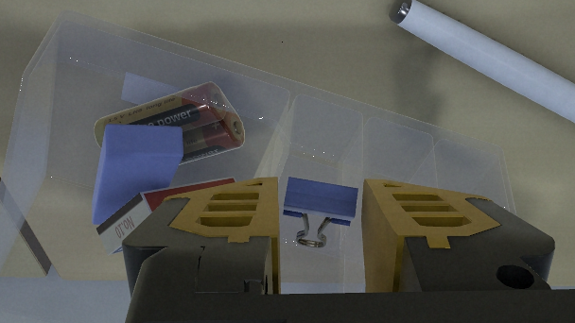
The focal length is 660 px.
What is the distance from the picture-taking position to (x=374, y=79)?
9.09 inches

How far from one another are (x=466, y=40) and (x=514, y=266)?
0.375 ft

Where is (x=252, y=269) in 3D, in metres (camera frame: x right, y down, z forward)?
(-0.005, 0.016, 0.098)

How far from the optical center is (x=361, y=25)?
0.707ft

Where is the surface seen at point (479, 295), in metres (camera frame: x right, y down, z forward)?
(0.027, 0.019, 0.092)

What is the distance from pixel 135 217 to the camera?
8.92 inches

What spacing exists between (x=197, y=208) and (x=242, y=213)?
1.1 centimetres

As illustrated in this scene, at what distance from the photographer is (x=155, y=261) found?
0.329 ft

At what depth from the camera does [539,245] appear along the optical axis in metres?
0.110

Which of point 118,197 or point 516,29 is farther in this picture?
point 118,197

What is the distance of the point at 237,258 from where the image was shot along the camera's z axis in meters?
0.101

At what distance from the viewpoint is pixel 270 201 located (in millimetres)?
141

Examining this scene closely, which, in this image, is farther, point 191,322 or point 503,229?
point 503,229

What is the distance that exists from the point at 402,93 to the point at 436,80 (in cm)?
1.3

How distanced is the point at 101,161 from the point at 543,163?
0.164m

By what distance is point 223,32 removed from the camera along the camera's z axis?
0.729ft

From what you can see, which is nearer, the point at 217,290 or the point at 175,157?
the point at 217,290

